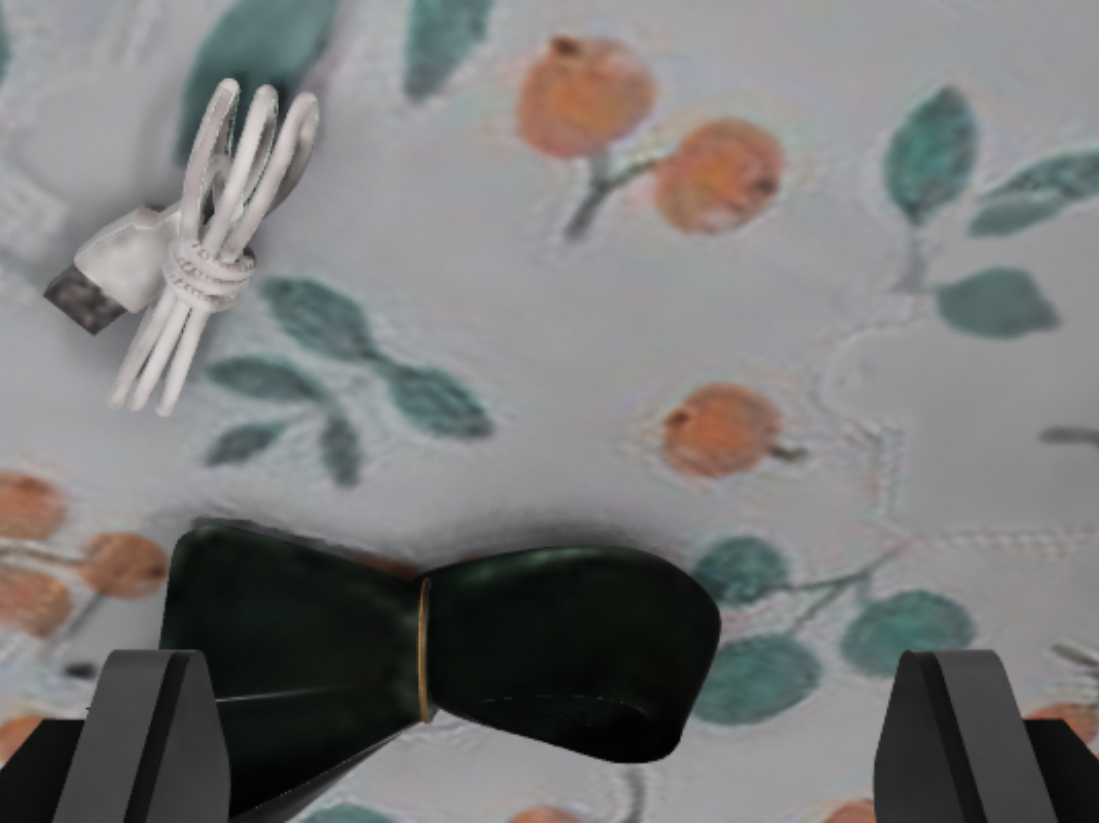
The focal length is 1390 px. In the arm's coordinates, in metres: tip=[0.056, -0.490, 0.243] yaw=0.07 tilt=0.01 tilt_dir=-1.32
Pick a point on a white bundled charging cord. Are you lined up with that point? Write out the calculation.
White bundled charging cord: at (132, 260)
Spot straight below the gripper: (543, 8)
Gap right in the picture ≈ -0.073 m
Gap up in the picture ≈ -0.043 m
Picture right, in the arm's axes = (cos(yaw), sin(yaw)) = (cos(0.07), sin(0.07)) = (0.998, 0.070)
Picture up, in the arm's axes = (-sin(yaw), cos(yaw)) = (-0.070, 0.998)
Move = gap right × picture right + gap up × picture up = -0.073 × (0.998, 0.070) + (-0.043) × (-0.070, 0.998) = (-0.070, -0.048) m
Target = tip + move = (0.056, -0.490) + (-0.070, -0.048) = (-0.014, -0.538) m
Distance to move = √((-0.070)² + (-0.048)²) = 0.085 m
Lined up (within 0.02 m)? 0.085 ≥ 0.02, so no
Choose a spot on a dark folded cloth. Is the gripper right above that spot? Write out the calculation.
Dark folded cloth: at (324, 656)
Spot straight below the gripper: (543, 8)
Gap right in the picture ≈ -0.046 m
Gap up in the picture ≈ -0.131 m
Picture right, in the arm's axes = (cos(yaw), sin(yaw)) = (cos(0.07), sin(0.07)) = (0.998, 0.070)
Picture up, in the arm's axes = (-sin(yaw), cos(yaw)) = (-0.070, 0.998)
Move = gap right × picture right + gap up × picture up = -0.046 × (0.998, 0.070) + (-0.131) × (-0.070, 0.998) = (-0.037, -0.134) m
Target = tip + move = (0.056, -0.490) + (-0.037, -0.134) = (0.019, -0.624) m
Distance to move = √((-0.037)² + (-0.134)²) = 0.139 m
Lined up (within 0.02 m)? 0.139 ≥ 0.02, so no
